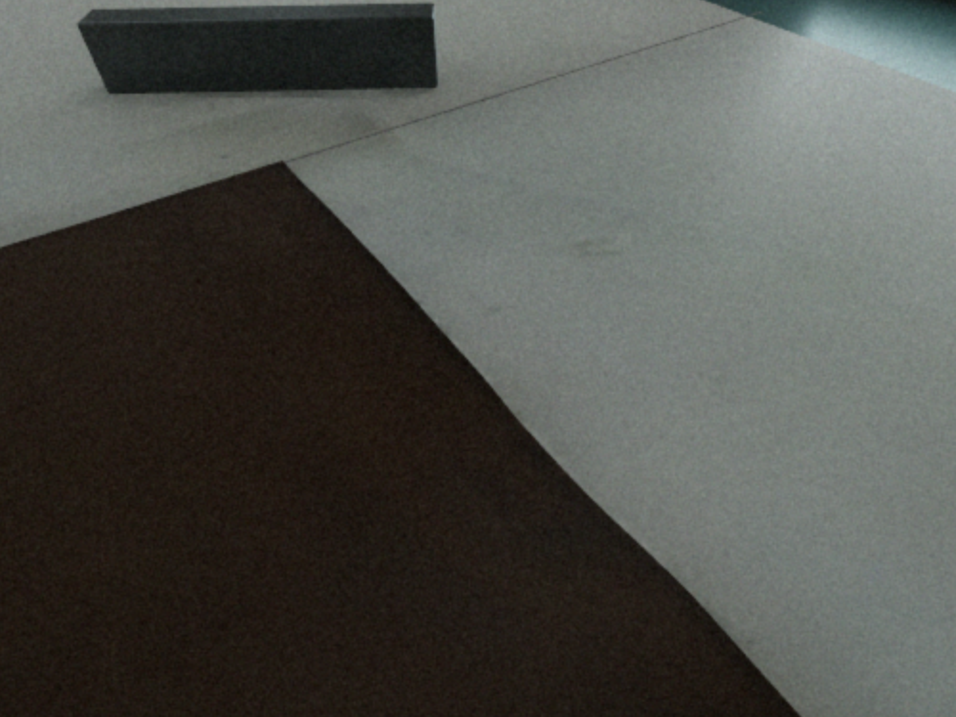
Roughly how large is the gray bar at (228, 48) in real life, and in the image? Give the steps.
Real span: about 32.1 cm
Edges: (89, 51), (437, 45)
Apparent span = sqrt((437 - 89)^2 + (51 - 45)^2) = 348 px
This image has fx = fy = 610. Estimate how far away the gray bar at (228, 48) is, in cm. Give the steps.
Distance = focal length * real span / apparent span = 610 * 32.1 / 348 = 56.3 cm
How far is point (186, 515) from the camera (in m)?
0.293
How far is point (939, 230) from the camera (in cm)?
43.5
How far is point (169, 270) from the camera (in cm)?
41.3
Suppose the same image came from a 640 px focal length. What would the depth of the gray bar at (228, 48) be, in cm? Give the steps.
Distance = focal length * real span / apparent span = 640 * 32.1 / 348 = 59.0 cm
